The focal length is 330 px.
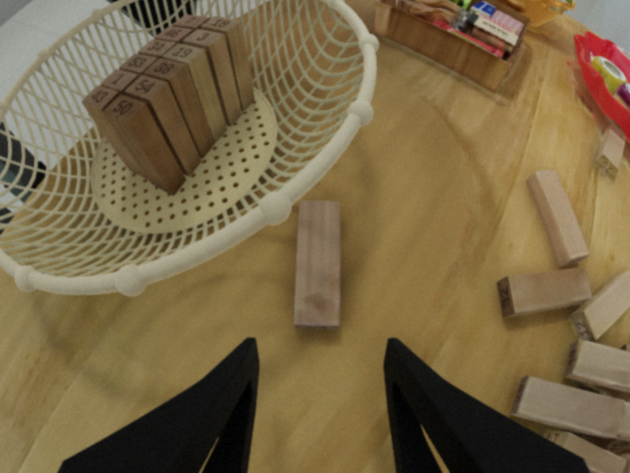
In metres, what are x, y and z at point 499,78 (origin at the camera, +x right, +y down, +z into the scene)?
(0.153, -0.131, 0.222)

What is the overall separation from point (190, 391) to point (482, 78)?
0.965ft

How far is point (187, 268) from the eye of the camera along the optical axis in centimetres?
9.9

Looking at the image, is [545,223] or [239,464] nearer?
[239,464]

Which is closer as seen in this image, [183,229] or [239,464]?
[239,464]

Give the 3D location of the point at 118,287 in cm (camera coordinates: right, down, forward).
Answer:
(-6.2, 1.6, 9.1)

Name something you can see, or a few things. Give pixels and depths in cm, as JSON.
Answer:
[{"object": "cream basket", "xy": [193, 206], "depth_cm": 18.3}, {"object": "tan block", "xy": [321, 287], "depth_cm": 15.5}, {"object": "red dish", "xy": [628, 125], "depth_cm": 20.3}]

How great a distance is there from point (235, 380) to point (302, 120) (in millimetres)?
155

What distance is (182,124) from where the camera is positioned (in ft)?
0.531

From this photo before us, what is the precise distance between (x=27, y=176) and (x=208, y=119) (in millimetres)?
425

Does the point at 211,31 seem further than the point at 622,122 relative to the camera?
No

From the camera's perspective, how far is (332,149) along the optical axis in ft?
0.370

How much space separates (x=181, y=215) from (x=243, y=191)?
0.129ft

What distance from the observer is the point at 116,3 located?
18.0cm

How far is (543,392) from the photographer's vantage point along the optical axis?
0.127 meters

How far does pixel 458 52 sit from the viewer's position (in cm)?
22.9

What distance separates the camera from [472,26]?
237 mm

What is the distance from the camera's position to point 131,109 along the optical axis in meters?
0.129
